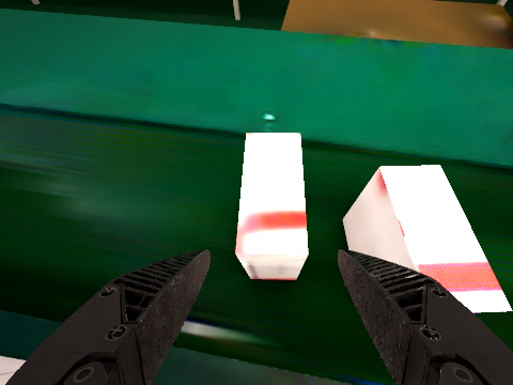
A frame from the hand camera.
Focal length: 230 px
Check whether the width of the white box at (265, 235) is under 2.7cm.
nope
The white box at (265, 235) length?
Roughly 17.0cm.
